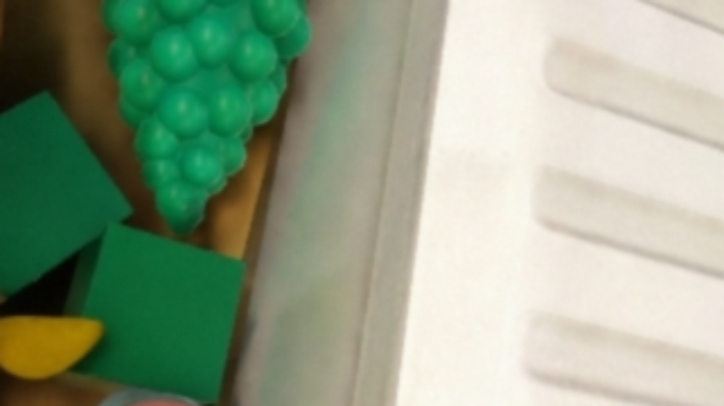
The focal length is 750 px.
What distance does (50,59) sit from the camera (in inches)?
6.68

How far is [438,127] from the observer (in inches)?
3.54

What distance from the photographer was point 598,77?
0.337 feet

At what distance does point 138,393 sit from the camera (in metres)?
0.137

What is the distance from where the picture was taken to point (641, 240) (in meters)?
0.099

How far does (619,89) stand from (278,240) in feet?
0.331

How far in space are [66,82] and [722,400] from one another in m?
0.146

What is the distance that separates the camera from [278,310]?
0.168 m

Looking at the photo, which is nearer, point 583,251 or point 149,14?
point 583,251

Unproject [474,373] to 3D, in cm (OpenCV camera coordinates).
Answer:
(1.2, 1.9, 8.4)

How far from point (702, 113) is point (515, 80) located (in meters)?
0.031

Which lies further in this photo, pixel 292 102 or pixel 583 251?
pixel 292 102

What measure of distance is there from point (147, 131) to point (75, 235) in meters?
0.028

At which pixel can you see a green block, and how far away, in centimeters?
(50, 190), 13.9 centimeters

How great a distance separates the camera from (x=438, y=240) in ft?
0.283

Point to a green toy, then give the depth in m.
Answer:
(186,82), 0.158 m

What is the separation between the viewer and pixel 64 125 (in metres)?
0.143

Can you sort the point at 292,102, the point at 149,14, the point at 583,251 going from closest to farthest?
the point at 583,251, the point at 149,14, the point at 292,102

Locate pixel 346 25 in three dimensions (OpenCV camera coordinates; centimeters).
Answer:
(-0.4, -4.2, 17.9)
